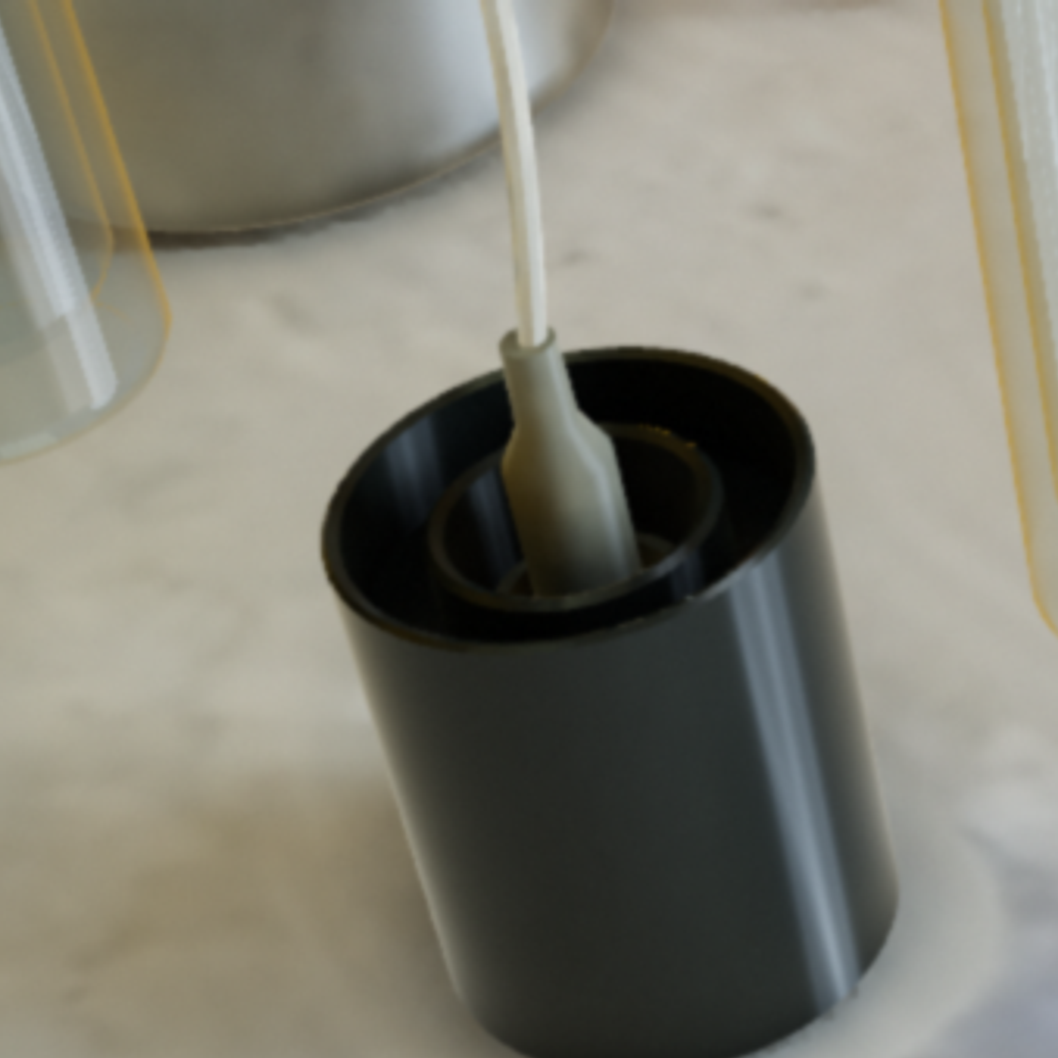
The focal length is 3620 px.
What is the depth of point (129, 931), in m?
0.263
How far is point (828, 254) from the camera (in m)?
0.315
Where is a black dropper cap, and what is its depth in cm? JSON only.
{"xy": [663, 653], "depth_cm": 21.9}
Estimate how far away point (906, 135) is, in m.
0.328
